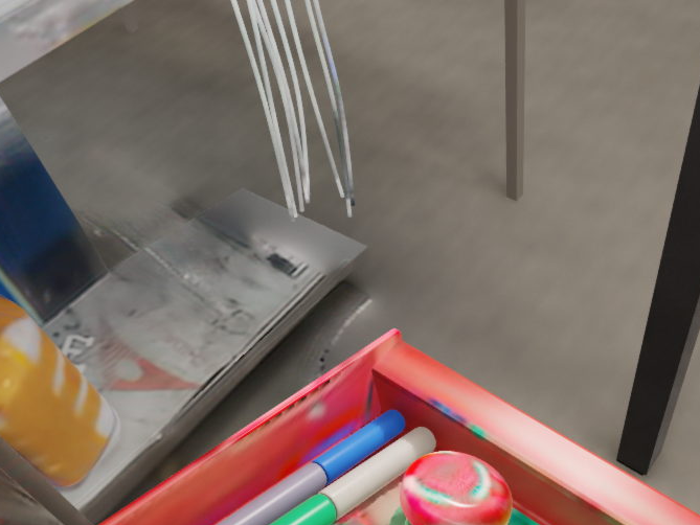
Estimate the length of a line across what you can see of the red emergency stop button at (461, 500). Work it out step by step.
Real size: about 3.6 cm
Edge pixels: (400, 485), (511, 513)
Size in pixels = sqrt((511 - 400)^2 + (513 - 485)^2) = 114 px
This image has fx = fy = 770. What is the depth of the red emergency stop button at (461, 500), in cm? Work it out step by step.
Depth = focal length * real size / size in pixels = 770 * 3.6 / 114 = 24.3 cm
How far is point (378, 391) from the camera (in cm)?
29.8
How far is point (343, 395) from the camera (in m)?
0.279
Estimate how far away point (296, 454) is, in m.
0.270
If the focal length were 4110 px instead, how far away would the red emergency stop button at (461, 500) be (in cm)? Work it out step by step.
Depth = focal length * real size / size in pixels = 4110 * 3.6 / 114 = 129.8 cm
